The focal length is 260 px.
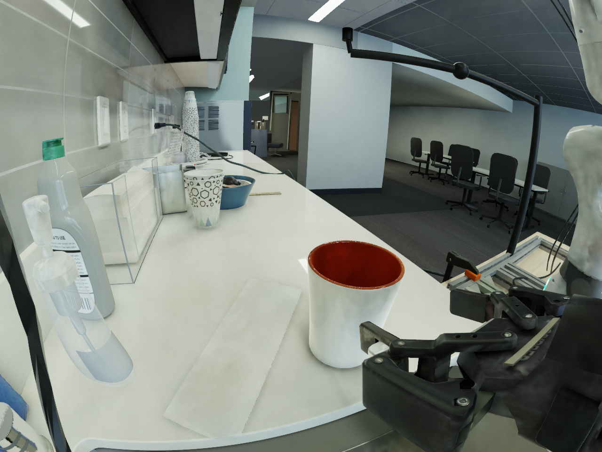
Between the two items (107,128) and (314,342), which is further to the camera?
(107,128)

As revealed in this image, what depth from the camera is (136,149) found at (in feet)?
2.434

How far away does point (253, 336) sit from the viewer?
0.272 metres

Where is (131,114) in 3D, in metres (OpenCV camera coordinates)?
(-0.542, -0.355, 0.661)

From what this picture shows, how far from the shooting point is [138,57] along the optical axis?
64.4 centimetres

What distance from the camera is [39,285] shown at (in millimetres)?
124

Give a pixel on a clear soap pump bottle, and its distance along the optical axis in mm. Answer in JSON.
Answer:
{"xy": [96, 351], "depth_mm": 157}

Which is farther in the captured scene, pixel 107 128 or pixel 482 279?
pixel 482 279

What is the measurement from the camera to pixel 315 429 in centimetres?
20.2

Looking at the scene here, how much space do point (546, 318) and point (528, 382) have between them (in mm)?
69

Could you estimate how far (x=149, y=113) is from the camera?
89.0 centimetres

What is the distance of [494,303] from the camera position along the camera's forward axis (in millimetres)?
144

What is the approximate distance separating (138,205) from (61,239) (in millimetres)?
223

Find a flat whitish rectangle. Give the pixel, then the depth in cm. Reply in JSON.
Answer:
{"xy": [251, 333], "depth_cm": 27.7}

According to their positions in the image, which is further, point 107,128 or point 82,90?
point 107,128

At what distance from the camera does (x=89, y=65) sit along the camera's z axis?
33.4cm

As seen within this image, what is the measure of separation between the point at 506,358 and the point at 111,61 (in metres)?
0.813

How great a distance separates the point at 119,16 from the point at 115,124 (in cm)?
30.4

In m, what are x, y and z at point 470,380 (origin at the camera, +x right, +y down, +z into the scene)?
(0.065, 0.060, 0.074)
